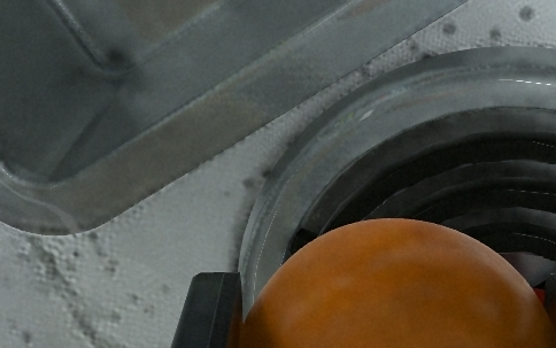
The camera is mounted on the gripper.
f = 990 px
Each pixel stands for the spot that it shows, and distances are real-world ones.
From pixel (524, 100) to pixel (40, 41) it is 14.8 cm.
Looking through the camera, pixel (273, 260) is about 24.5 cm away.
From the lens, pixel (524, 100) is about 22.1 cm away.
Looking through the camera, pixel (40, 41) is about 29.5 cm away.
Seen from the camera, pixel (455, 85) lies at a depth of 22.3 cm.
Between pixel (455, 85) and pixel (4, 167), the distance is 11.7 cm.
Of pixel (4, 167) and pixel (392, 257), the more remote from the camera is pixel (4, 167).
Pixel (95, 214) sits 25.8 cm from the camera.
